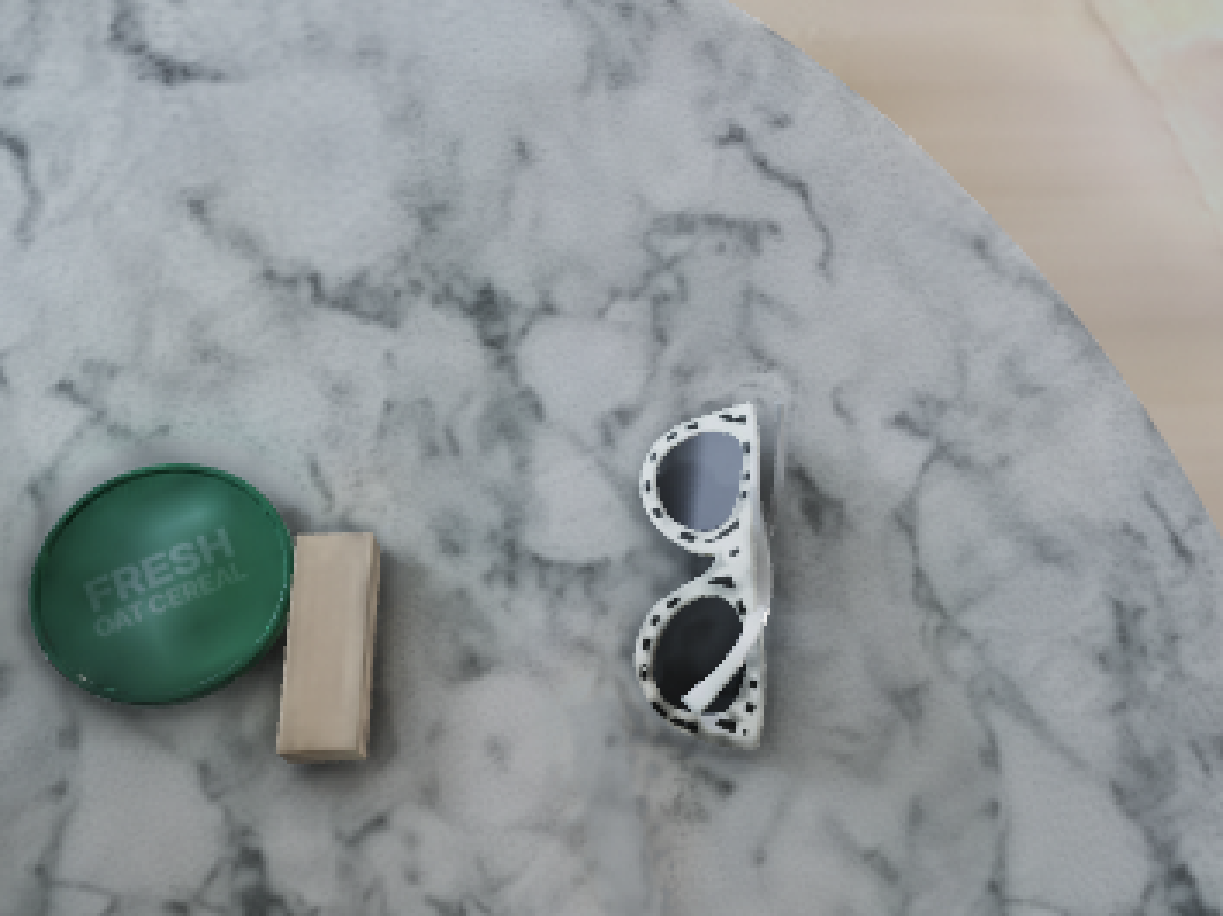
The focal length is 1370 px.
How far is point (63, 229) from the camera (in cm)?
51.0
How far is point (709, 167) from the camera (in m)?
0.54
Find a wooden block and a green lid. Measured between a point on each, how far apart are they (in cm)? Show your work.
Wooden block: pixel (326, 675), depth ≈ 43.9 cm
Green lid: pixel (219, 554), depth ≈ 46.3 cm
Gap in the image plane ≈ 5.8 cm
Depth gap = 46.3 − 43.9 = 2.4 cm
Total distance = √(gap in the image plane² + depth gap²) = √(5.8² + 2.4²) = 6.3 cm
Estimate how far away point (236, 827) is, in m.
0.43
